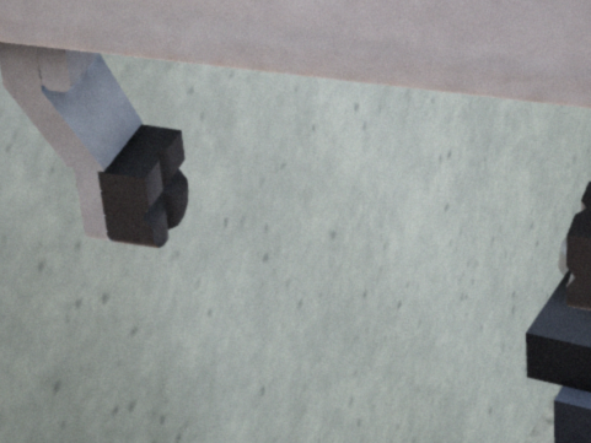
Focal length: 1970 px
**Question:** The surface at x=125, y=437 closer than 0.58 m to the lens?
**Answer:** No

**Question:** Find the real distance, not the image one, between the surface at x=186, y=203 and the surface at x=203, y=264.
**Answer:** About 1.01 m

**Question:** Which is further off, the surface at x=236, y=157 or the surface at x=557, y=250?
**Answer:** The surface at x=557, y=250

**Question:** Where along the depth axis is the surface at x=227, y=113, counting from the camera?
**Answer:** About 1.38 m

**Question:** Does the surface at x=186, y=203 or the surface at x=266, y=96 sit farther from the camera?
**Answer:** The surface at x=266, y=96

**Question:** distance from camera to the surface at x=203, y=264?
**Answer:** About 1.39 m

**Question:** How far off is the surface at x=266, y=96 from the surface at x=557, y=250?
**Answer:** About 0.70 m

